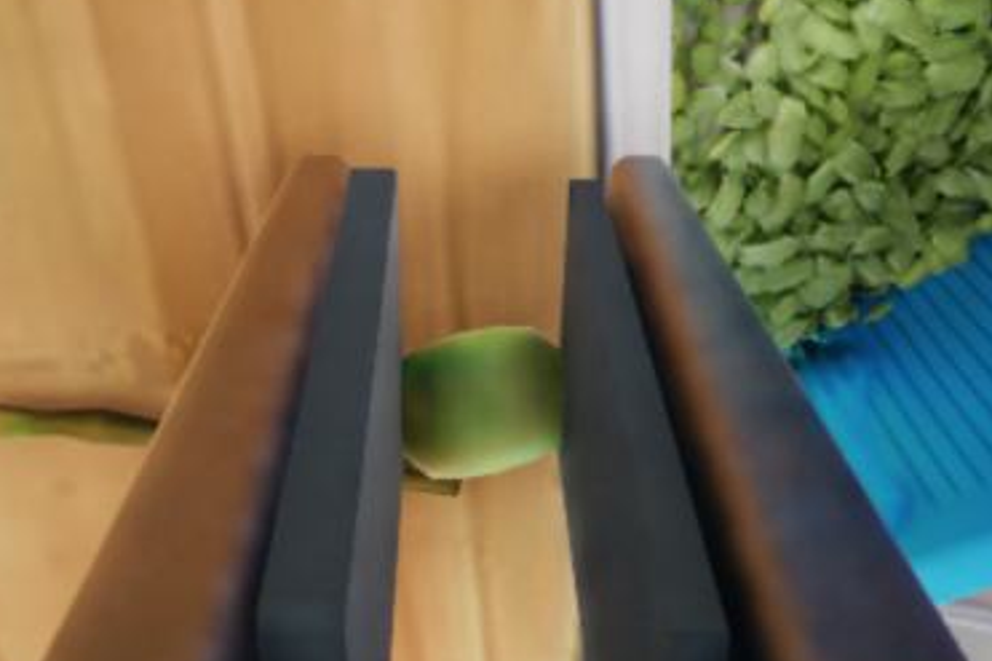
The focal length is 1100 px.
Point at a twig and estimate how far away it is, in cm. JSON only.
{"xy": [22, 424], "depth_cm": 9.4}
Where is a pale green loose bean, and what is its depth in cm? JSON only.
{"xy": [485, 378], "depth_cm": 7.5}
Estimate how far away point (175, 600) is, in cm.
3.7
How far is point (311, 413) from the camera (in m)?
0.048
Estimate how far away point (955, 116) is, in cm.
37.2
